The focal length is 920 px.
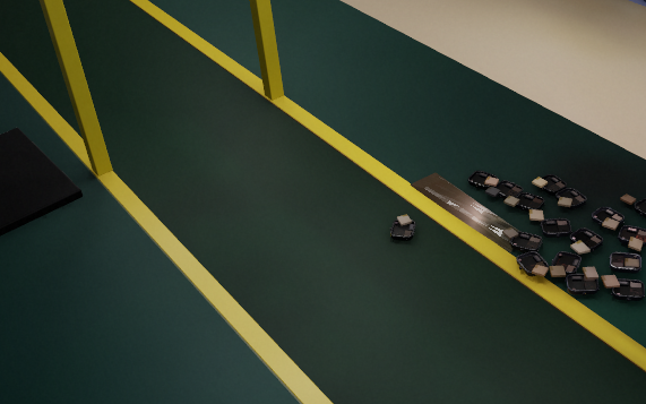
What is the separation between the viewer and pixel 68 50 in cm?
155.6

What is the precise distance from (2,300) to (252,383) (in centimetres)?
46.5

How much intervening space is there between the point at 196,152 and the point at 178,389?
0.595 meters

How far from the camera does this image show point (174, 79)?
6.492ft

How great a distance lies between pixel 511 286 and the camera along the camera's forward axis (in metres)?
1.366

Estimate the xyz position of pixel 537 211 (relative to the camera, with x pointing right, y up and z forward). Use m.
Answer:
(0.345, -0.015, 1.473)

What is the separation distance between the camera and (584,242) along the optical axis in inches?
55.56

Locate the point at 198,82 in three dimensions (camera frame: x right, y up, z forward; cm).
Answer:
(-26.6, 25.6, 196.0)

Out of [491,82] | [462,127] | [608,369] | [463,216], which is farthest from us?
[491,82]

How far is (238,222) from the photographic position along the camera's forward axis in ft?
5.112

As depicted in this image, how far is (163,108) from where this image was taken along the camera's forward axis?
1.888 m

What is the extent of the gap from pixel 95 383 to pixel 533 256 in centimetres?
67.3

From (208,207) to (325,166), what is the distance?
225mm

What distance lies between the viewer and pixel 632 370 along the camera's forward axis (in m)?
1.216

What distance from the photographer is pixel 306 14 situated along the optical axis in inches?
85.09

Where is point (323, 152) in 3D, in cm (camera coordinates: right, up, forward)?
(0.0, 9.2, 170.0)

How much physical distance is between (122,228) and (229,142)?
0.968 ft

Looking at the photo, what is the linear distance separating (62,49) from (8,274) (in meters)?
0.387

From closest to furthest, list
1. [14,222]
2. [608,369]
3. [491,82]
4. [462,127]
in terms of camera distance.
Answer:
[608,369]
[14,222]
[462,127]
[491,82]

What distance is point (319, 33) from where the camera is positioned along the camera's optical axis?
2.076 m

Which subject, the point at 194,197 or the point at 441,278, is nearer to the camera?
the point at 441,278

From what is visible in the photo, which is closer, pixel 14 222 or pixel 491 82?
pixel 14 222

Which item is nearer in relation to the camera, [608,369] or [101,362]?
[608,369]
